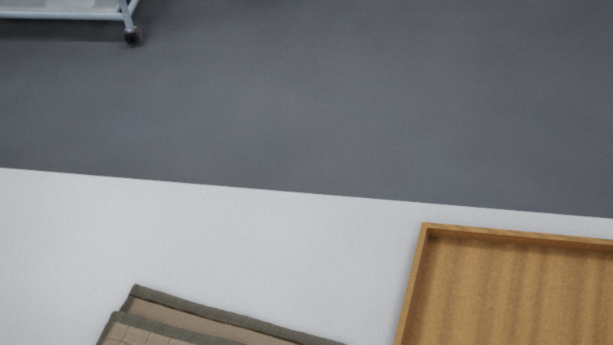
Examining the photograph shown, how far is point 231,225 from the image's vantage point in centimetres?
146.3

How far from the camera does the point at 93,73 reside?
2922mm

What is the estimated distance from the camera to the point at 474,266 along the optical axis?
4.409 feet

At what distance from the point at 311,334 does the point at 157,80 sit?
64.11 inches

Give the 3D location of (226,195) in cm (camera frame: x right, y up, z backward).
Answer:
(-10.7, -3.0, -149.7)

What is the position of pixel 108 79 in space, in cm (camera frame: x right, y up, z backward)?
(-51.0, 23.9, -289.7)

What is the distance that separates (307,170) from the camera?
2.568 meters

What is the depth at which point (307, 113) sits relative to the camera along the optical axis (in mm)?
2684

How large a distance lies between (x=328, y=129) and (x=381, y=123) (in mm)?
124

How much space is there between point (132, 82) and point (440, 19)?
79.6 cm

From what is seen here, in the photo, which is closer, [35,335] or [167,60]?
[35,335]

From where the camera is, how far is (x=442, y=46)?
274.4 cm

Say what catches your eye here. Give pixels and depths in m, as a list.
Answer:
- wooden tray wall (593,245): 1.316 m

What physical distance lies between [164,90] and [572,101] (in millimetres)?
999

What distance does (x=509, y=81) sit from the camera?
262.9cm

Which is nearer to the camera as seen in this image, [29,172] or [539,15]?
[29,172]

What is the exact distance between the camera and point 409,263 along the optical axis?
4.507 ft

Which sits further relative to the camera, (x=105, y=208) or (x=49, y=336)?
(x=105, y=208)
